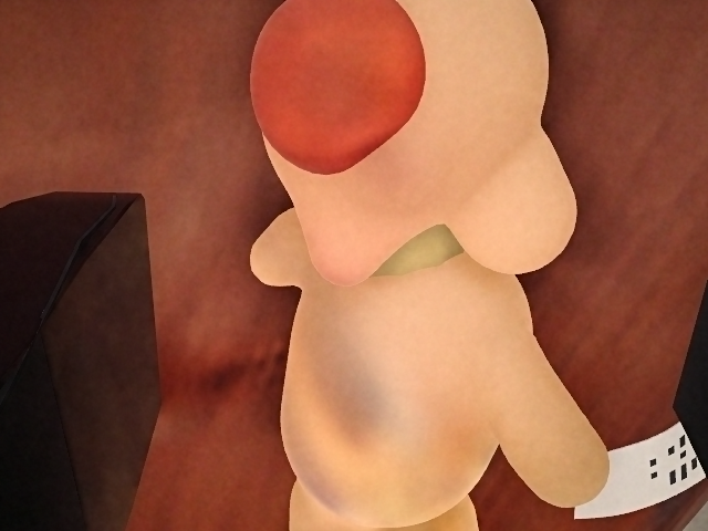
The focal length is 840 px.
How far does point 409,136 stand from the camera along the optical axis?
66 mm

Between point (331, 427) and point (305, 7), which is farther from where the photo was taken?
point (331, 427)

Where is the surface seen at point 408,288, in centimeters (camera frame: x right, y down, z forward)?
(0.5, 0.2, 8.1)

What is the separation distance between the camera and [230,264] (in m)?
0.102

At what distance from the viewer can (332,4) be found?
0.205 feet

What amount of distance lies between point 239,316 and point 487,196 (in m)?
0.043

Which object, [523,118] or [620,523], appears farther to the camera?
[620,523]

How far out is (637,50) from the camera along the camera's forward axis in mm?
88

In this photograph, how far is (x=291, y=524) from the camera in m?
0.101

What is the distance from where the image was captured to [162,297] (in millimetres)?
104

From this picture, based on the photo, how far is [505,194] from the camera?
0.245 ft

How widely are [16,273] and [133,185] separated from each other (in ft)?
0.140

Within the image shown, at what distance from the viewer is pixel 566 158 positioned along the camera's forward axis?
9.5cm

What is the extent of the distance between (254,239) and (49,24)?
32 millimetres

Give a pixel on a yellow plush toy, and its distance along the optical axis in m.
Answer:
[441,95], 0.066 m

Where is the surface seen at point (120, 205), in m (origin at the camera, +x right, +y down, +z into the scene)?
(-0.018, -0.005, 0.064)

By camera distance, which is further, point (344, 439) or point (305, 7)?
point (344, 439)

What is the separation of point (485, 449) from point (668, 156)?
39mm
